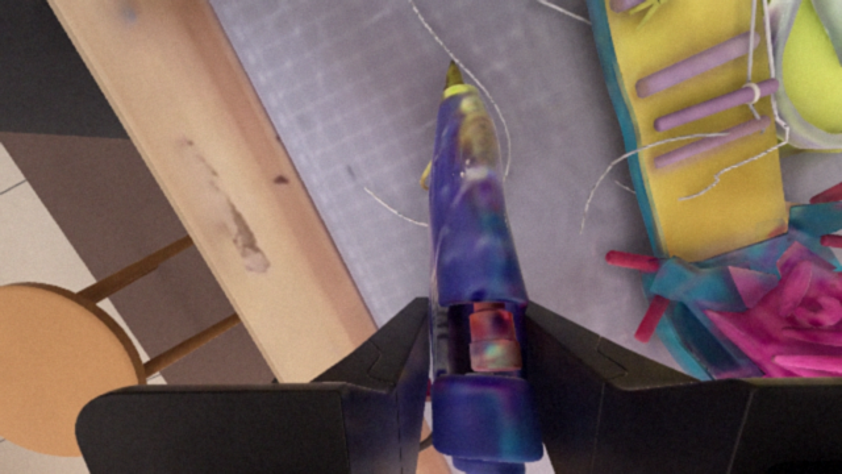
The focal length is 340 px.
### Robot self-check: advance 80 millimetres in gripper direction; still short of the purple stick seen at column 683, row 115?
No

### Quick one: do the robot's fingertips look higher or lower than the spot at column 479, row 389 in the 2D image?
Higher

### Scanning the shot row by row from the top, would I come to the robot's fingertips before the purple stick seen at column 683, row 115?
No

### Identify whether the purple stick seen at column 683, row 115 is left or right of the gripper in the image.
right

